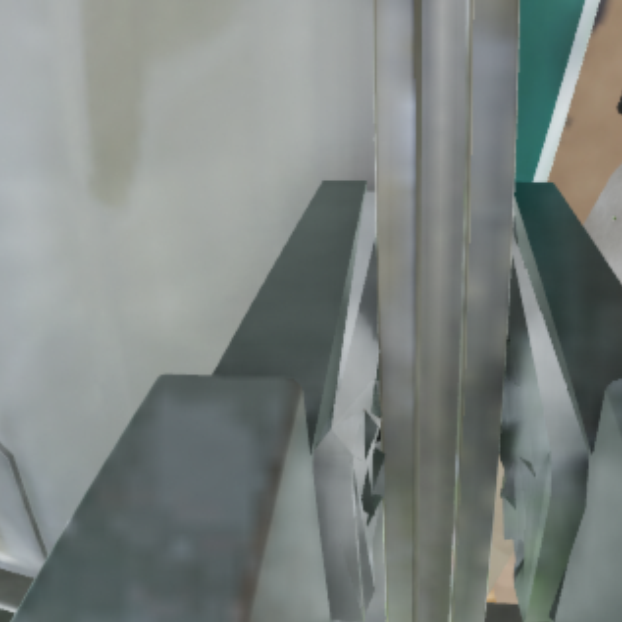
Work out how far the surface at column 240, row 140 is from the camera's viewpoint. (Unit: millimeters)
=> 76 millimeters.
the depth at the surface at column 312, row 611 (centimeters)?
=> 3.5 centimeters.
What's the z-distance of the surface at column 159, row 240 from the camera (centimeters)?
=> 8.4 centimeters.
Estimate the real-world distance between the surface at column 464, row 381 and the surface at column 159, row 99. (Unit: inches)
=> 1.9 inches.
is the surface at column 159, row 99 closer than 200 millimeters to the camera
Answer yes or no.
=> Yes.
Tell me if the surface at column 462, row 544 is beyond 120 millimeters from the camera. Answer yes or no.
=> No.
